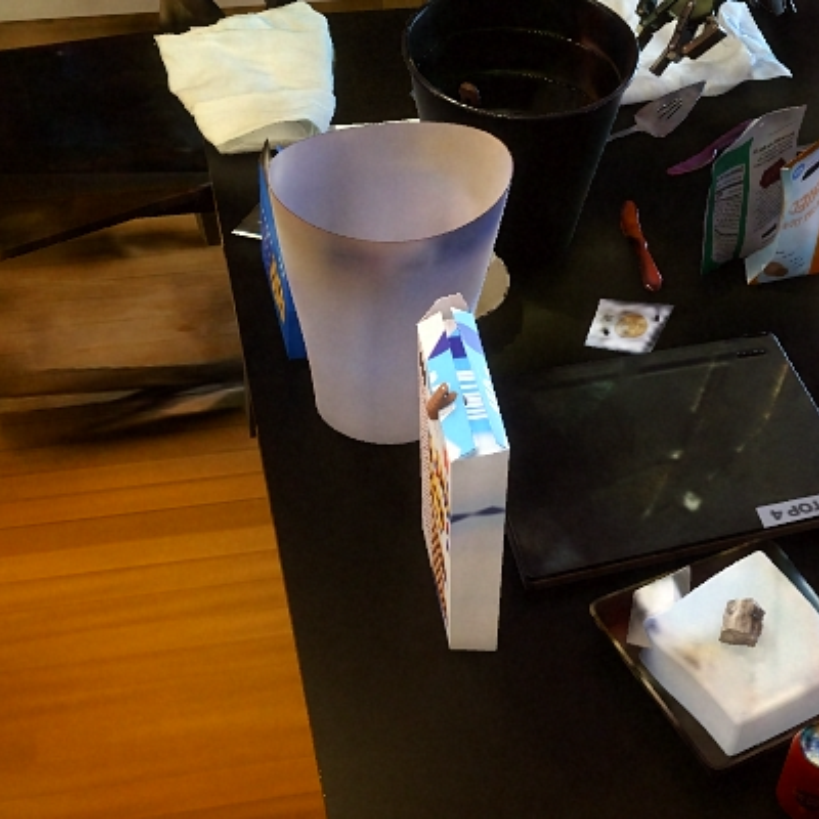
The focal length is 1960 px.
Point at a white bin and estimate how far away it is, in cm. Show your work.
Position in the image: (418, 236)
Edge pixels: (293, 300), (489, 264)
Size in pixels = sqrt((489 - 293)**2 + (300 - 264)**2) = 199 px
True size ~ 20.8 cm
Distance from the camera = focal length * true size / size in pixels = 1960 * 20.8 / 199 = 204.9 cm
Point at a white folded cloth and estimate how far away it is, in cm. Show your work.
Position in the image: (281, 66)
Edge pixels: (180, 99), (331, 65)
Size in pixels = sqrt((331 - 180)**2 + (99 - 65)**2) = 155 px
True size ~ 21.4 cm
Distance from the camera = focal length * true size / size in pixels = 1960 * 21.4 / 155 = 270.6 cm
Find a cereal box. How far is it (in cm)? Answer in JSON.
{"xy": [461, 441], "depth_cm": 177.3}
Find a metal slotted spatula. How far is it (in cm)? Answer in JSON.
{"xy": [648, 125], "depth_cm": 264.8}
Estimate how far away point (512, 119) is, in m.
2.18
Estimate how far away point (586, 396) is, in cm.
222.6
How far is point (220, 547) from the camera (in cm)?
305.0
